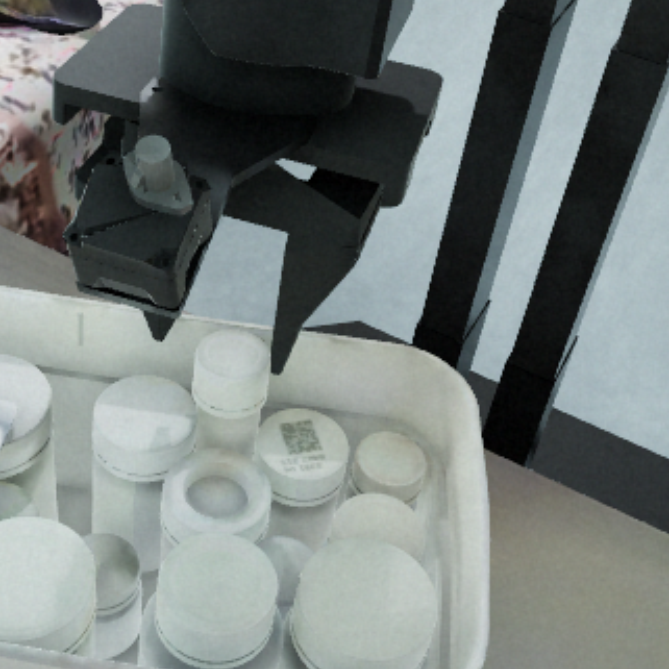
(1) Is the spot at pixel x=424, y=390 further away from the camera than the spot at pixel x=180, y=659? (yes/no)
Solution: yes
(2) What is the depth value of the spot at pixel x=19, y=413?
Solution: Roughly 0.378 m.
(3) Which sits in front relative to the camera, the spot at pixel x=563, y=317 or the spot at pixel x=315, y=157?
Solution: The spot at pixel x=315, y=157, it seems.
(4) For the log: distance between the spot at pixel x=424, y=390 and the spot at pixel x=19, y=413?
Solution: They're about 0.140 m apart.
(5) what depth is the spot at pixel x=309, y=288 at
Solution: Its depth is about 0.329 m.
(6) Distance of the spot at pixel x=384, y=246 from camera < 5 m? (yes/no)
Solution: yes
